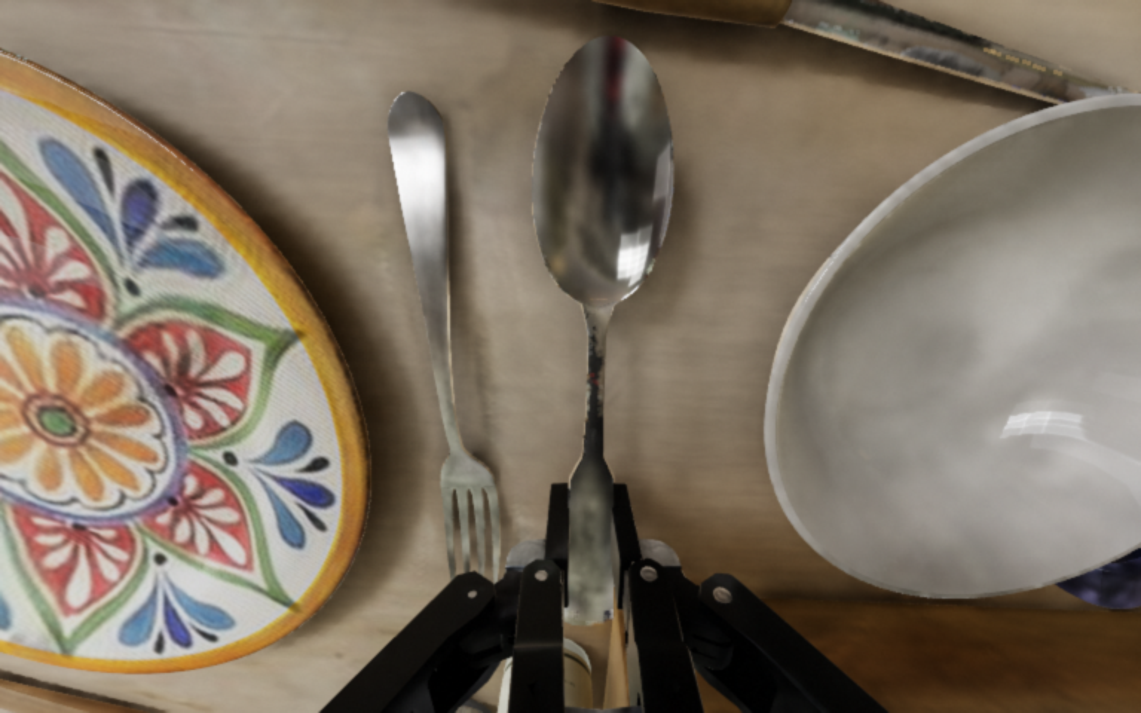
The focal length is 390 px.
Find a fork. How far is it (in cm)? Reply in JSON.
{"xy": [416, 178], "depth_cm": 13.6}
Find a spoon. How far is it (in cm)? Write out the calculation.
Position in the image: (624, 199)
Endpoints: (603, 35), (603, 623)
Span in the image = 623 - 35 = 588 px
Physical span ~ 19.1 cm
Distance from the camera = focal length * physical span / span in the image = 390 * 19.1 / 588 = 12.7 cm
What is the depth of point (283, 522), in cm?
16.8
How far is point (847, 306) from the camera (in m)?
0.15
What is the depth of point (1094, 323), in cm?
13.1
